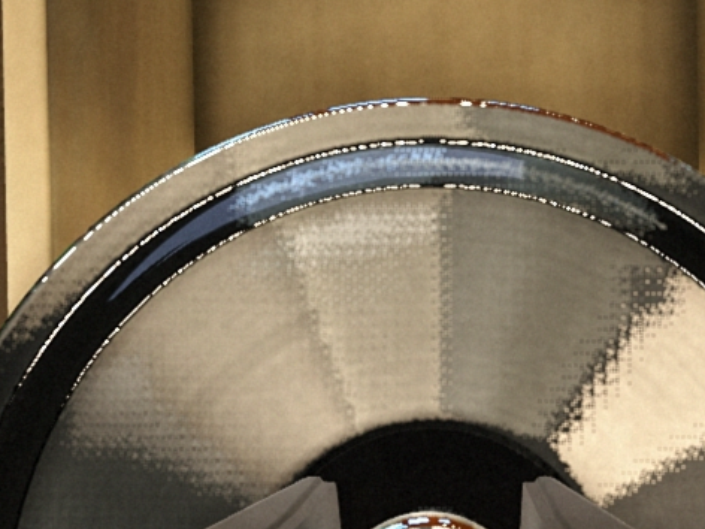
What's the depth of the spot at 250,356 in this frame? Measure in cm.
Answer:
Roughly 10.8 cm.
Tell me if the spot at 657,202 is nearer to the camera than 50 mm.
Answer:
No.
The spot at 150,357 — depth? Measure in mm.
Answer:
Roughly 110 mm.
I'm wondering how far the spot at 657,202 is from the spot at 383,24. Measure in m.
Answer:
Roughly 0.126 m.
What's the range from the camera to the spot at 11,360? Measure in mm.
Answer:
Roughly 109 mm.
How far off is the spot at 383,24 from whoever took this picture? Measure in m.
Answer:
Roughly 0.222 m.
